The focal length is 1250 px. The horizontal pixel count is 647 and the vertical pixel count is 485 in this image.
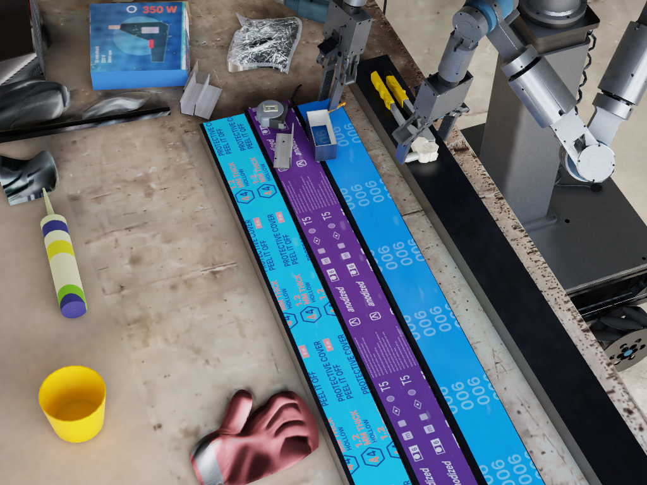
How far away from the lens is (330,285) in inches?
87.89

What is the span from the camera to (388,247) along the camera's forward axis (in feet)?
7.520

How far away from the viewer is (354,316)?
219.0 cm

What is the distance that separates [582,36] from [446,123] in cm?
49.4

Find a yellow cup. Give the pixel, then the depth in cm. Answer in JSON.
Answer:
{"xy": [76, 388], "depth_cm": 209.2}

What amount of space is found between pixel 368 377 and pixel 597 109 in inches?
23.16

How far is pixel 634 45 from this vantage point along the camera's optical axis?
203.4 centimetres

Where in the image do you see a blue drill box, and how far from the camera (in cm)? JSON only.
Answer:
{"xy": [131, 53], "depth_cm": 258.3}

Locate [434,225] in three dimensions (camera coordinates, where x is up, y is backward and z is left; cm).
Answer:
(3.2, -237.4, -21.0)

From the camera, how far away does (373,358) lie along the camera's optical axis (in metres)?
2.135

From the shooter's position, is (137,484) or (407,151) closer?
(137,484)

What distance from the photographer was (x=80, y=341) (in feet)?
7.182

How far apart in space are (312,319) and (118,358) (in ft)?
1.125

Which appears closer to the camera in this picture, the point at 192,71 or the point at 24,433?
the point at 24,433

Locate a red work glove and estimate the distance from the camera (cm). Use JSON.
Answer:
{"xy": [235, 454], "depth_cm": 203.7}

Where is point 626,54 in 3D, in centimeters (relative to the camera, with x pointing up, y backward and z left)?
(30.6, -204.0, -49.4)

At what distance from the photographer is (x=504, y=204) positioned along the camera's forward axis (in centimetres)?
242.4

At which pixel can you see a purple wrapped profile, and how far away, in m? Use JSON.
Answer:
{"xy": [320, 232], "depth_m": 2.309}

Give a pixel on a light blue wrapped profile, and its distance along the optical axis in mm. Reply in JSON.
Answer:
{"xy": [331, 405], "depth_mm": 2074}

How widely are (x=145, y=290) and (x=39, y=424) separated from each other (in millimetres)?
319

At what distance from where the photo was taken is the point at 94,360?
216.6 cm
